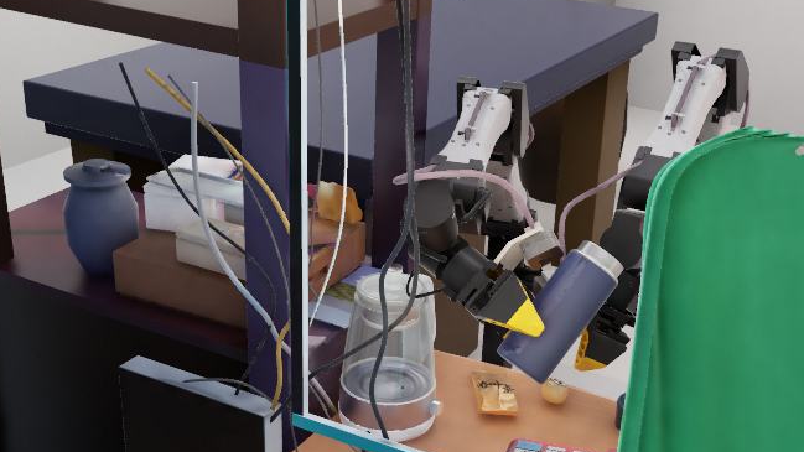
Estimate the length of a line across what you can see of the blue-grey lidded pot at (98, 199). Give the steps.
Physical size ≈ 16.1 cm
Edge pixels: (92, 158), (110, 274)
Size in pixels = √((110 − 92)² + (274 − 158)²) = 117 px
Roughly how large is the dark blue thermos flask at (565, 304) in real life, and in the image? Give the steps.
Physical size ≈ 16.4 cm
Edge pixels: (518, 368), (606, 251)
Size in pixels = √((606 − 518)² + (368 − 251)²) = 146 px
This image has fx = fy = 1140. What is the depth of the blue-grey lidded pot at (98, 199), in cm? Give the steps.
Distance = focal length × physical size ÷ size in pixels = 1140 × 16.1 ÷ 117 = 156.9 cm
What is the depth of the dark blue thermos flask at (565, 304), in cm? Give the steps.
Distance = focal length × physical size ÷ size in pixels = 1140 × 16.4 ÷ 146 = 128.1 cm
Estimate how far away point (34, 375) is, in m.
1.678
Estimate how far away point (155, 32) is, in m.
1.295
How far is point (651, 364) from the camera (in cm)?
110.6
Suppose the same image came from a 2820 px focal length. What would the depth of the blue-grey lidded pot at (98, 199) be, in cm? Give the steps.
Distance = focal length × physical size ÷ size in pixels = 2820 × 16.1 ÷ 117 = 388.1 cm
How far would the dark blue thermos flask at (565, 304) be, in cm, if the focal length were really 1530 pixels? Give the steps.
Distance = focal length × physical size ÷ size in pixels = 1530 × 16.4 ÷ 146 = 171.9 cm
